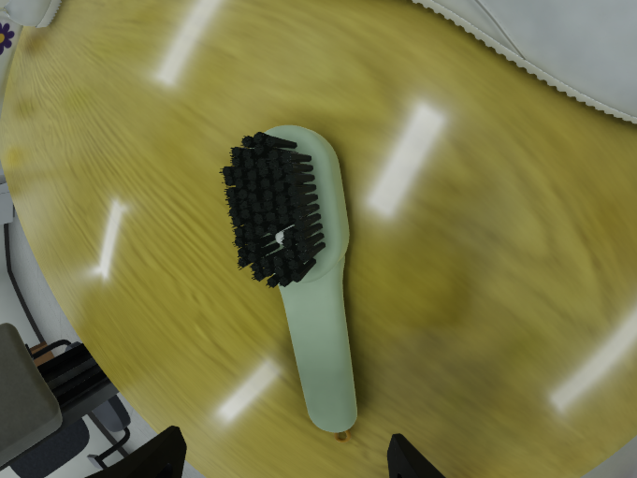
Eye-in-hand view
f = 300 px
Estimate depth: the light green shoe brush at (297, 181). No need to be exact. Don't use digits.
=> ten centimetres
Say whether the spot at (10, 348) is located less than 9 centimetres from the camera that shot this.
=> no
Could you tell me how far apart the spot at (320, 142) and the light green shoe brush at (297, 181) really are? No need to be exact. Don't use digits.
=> two centimetres
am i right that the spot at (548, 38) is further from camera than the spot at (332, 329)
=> no
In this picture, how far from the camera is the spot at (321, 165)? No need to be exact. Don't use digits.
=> eleven centimetres
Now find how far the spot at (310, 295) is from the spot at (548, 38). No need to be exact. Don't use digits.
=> fourteen centimetres
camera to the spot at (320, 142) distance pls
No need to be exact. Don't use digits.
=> eleven centimetres
